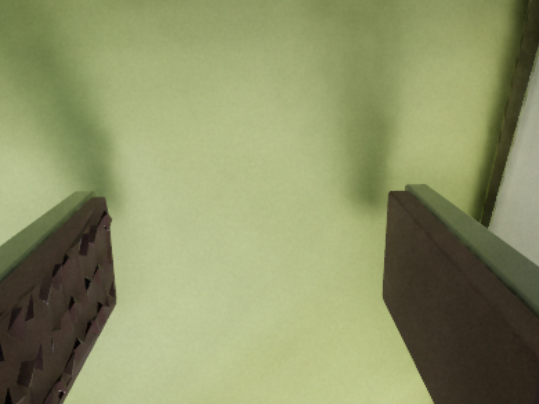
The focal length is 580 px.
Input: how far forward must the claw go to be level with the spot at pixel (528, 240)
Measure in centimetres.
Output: 1.4 cm.
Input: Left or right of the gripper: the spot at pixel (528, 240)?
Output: Right.
